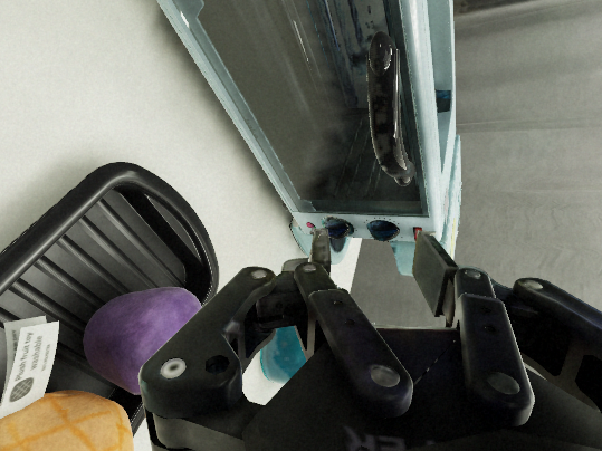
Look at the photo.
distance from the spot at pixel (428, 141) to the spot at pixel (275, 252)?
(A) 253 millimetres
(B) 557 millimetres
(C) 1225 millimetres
(A) 253 millimetres
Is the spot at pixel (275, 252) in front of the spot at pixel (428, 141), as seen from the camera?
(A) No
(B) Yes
(A) No
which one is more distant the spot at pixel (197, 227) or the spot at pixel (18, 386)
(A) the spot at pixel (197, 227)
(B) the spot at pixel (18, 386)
(A) the spot at pixel (197, 227)
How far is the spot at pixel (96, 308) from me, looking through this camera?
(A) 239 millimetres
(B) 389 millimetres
(A) 239 millimetres
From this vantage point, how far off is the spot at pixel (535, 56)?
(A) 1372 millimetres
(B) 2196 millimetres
(A) 1372 millimetres
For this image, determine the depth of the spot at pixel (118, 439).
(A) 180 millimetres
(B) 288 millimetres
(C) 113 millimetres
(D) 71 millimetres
(A) 180 millimetres
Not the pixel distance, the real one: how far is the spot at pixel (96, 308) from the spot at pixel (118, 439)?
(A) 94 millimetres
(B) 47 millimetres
(A) 94 millimetres
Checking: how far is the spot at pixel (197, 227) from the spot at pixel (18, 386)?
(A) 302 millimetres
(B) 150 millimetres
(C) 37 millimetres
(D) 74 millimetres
(B) 150 millimetres
